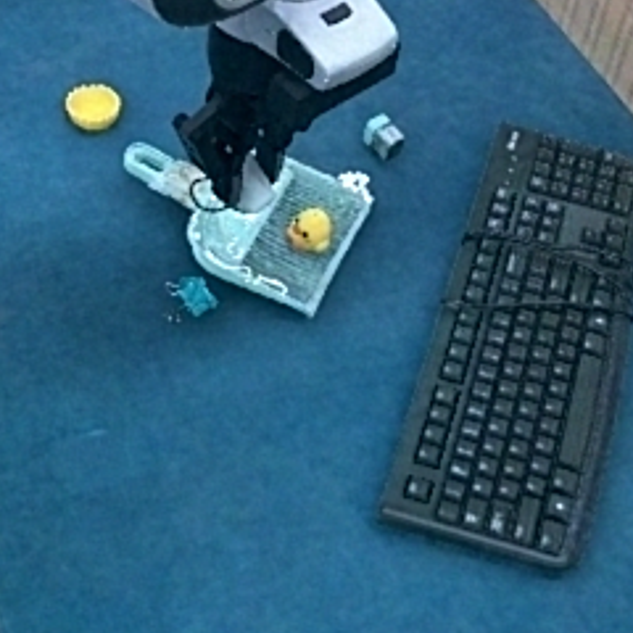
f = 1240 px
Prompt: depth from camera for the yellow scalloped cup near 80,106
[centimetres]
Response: 114.7

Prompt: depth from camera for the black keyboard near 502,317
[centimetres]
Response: 100.6

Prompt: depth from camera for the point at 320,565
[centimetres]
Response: 87.3

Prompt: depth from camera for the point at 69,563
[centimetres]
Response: 86.0

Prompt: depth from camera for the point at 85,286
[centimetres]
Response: 102.1

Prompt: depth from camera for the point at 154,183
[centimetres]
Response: 104.9

